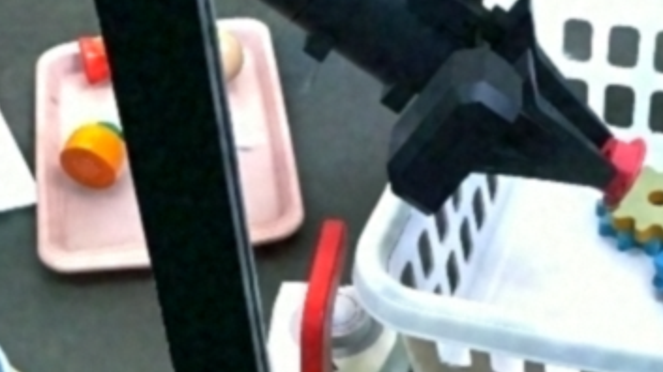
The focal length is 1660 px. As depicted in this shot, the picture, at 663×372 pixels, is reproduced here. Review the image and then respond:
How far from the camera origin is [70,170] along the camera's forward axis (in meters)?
0.957

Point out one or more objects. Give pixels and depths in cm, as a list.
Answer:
- red nut (628,173): 74.1 cm

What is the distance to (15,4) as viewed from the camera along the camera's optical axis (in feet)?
3.692

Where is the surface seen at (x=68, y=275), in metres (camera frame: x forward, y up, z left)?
(0.918, -0.049, 0.146)

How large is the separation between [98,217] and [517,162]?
312 mm

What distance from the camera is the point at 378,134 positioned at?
38.86 inches

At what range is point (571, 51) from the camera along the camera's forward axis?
103.1 cm

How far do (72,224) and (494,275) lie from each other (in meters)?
0.244

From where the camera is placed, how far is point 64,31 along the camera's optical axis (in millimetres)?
1097

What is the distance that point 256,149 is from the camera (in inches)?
38.72

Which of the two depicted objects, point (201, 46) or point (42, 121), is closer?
point (201, 46)

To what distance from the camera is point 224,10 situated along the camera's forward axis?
1.098 m

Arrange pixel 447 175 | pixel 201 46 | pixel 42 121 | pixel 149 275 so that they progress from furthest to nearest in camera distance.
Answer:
pixel 42 121 → pixel 149 275 → pixel 447 175 → pixel 201 46

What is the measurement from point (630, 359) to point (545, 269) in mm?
192

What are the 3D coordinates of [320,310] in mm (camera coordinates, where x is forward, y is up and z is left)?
(777, -58, 5)

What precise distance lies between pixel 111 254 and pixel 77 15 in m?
0.256

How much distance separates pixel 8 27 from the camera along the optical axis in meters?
1.106

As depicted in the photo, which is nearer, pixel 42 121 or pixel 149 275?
pixel 149 275
